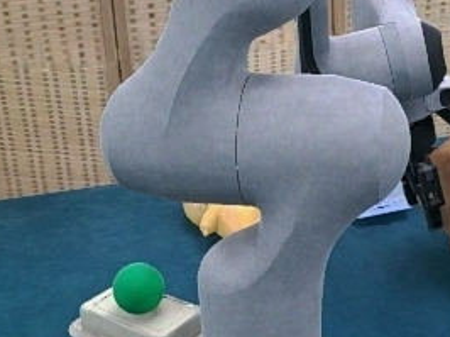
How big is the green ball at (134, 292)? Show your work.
True span ≈ 6.1 cm
Endpoints: (120, 307), (157, 270)
Span in pixels = √((157 − 120)² + (307 − 270)²) = 52 px
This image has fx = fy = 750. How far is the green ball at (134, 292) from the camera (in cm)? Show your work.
Distance from the camera = focal length × true span / span in pixels = 750 × 6.1 / 52 = 88.0 cm
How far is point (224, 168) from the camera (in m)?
0.578
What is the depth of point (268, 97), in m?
0.575
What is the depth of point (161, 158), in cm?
58.3
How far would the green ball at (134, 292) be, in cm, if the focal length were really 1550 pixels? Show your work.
Distance from the camera = focal length × true span / span in pixels = 1550 × 6.1 / 52 = 181.8 cm
